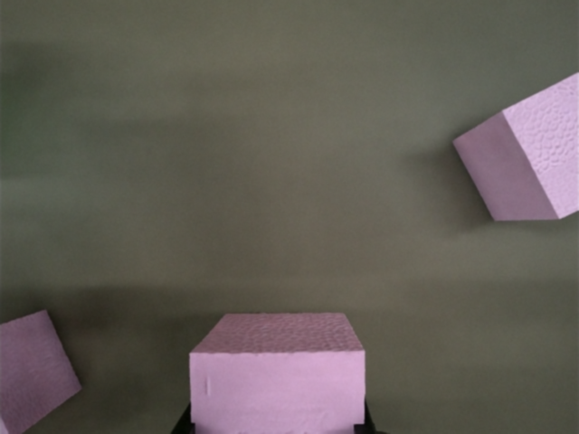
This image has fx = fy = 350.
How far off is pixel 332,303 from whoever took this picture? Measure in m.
0.238 meters

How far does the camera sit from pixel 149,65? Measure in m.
0.245 meters

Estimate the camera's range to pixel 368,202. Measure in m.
0.238 meters

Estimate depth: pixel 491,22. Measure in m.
0.237 meters

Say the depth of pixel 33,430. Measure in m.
0.243 meters

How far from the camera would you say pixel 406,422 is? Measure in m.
0.234 meters

